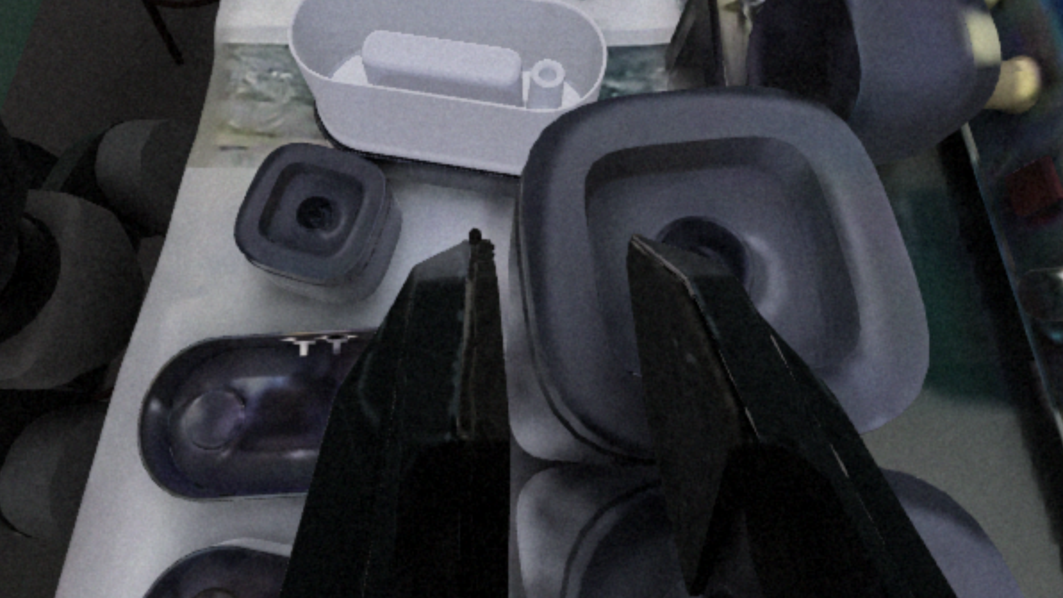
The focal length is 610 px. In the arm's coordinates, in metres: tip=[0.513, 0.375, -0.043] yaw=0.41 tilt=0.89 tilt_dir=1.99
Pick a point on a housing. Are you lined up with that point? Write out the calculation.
Housing: pixel (917, 15)
Where the gripper would land if lowered vertically: (547, 271)
Offset right in the image ≈ 0.136 m
Offset up in the image ≈ 0.111 m
Image right, in the arm's axes = (cos(yaw), sin(yaw)) = (cos(0.41), sin(0.41)) = (0.917, 0.399)
Image up, in the arm's axes = (-sin(yaw), cos(yaw)) = (-0.399, 0.917)
Move = offset right * image right + offset up * image up = 0.136 * (0.917, 0.399) + 0.111 * (-0.399, 0.917) = (0.080, 0.156) m
Target = tip + move = (0.513, 0.375) + (0.080, 0.156) = (0.593, 0.531) m
Distance to move = sqrt(0.080^2 + 0.156^2) = 0.175 m
Lined up (within 0.02 m)? 0.175 >= 0.02, so no
